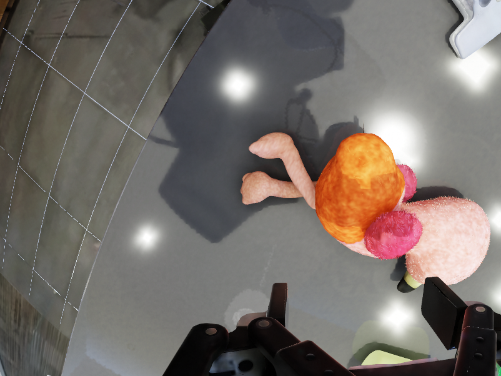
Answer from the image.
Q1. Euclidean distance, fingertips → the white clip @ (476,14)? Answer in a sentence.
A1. The distance separating the white clip @ (476,14) from the fingertips is 250 millimetres.

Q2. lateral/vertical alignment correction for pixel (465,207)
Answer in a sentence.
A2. The lateral and vertical move bringing the gripper in line with pixel (465,207) is 113 millimetres right and 26 millimetres up.

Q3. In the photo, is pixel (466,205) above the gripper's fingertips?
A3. Yes.

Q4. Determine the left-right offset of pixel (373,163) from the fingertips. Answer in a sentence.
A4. To line the gripper up with pixel (373,163), it needs to move 24 millimetres right.

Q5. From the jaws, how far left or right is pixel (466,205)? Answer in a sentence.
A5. Lining my fingers up with pixel (466,205) takes a sideways move of 114 millimetres right.

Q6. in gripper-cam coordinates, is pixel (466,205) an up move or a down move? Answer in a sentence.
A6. In the wrist camera frame, the gripper points at pixel (466,205) by going up.

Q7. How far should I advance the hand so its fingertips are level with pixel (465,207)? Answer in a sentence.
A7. Looking down the gripper's axis, the fingertips are behind pixel (465,207) by 94 millimetres.

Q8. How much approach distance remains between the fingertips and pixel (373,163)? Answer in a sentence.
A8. The fingertips would come level with pixel (373,163) after a forward move of 74 millimetres.

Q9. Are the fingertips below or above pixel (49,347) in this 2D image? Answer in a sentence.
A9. In the 2D image, the fingertips are above pixel (49,347).

